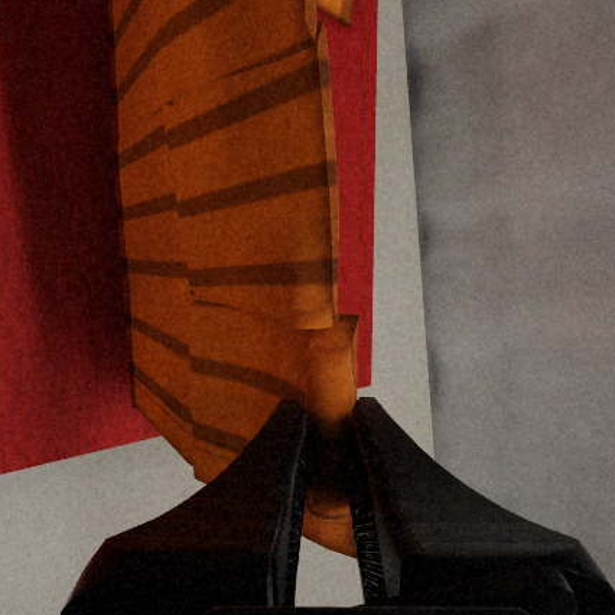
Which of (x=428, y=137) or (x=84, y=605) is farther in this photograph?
(x=428, y=137)

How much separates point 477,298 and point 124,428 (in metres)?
0.474

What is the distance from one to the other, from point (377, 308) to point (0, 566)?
0.449 m

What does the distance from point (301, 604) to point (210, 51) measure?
0.578 m

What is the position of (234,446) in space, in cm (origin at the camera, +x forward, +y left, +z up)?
(18.2, 2.6, -5.1)

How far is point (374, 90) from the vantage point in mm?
450

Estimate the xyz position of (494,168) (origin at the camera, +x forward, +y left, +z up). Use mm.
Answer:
(591, -217, 161)

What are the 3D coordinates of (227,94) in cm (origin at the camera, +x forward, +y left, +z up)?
(16.4, 2.5, 6.8)

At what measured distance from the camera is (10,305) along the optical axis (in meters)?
0.262

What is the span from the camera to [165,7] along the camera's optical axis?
18.6 cm

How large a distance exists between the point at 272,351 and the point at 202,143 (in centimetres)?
7.7

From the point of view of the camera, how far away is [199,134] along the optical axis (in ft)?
0.582

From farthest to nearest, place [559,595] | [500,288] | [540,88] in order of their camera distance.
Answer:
[500,288], [540,88], [559,595]

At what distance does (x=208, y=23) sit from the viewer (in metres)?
0.167

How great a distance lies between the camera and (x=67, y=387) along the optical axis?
0.929ft

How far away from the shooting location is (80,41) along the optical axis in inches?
11.03

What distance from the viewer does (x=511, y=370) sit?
2.068ft

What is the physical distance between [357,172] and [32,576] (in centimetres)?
40.6

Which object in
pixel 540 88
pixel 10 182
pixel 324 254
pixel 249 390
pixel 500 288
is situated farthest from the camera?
pixel 500 288

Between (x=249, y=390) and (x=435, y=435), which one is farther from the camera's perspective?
(x=435, y=435)

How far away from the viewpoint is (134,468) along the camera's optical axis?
0.419 metres

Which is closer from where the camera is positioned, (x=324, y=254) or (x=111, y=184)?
(x=324, y=254)

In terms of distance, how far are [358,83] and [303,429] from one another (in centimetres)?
39.6
